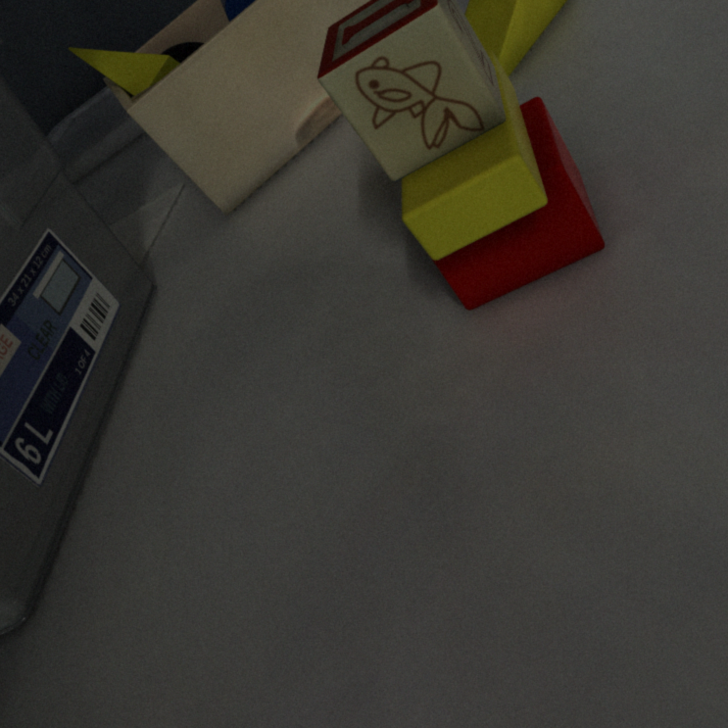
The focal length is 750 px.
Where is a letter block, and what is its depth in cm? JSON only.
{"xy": [419, 102], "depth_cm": 16.1}
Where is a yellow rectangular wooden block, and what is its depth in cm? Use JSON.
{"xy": [454, 215], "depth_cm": 15.9}
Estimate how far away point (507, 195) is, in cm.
15.7
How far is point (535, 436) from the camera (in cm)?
15.5
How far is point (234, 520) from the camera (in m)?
0.190
